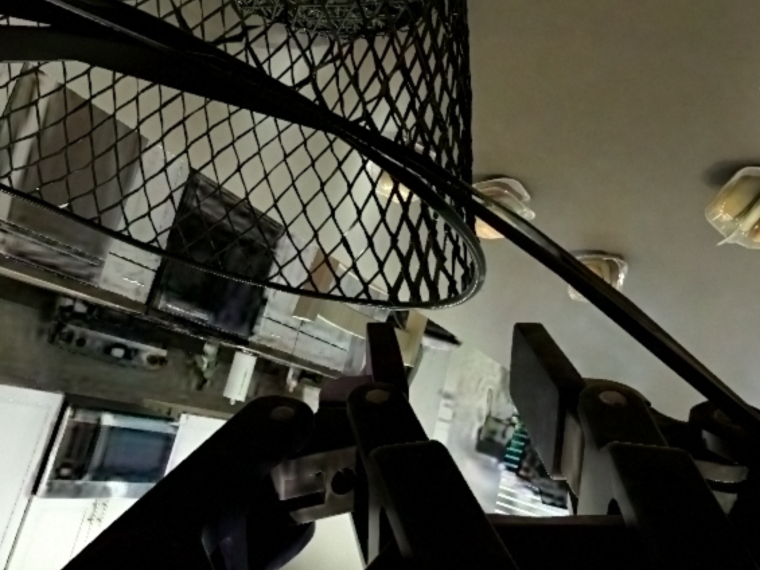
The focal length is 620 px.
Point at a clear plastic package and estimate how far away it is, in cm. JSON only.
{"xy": [747, 207], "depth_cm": 26.7}
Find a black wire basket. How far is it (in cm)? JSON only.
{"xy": [145, 20], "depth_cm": 8.6}
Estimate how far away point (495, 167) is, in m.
0.35
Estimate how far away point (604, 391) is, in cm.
12.2
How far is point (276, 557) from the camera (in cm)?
11.2
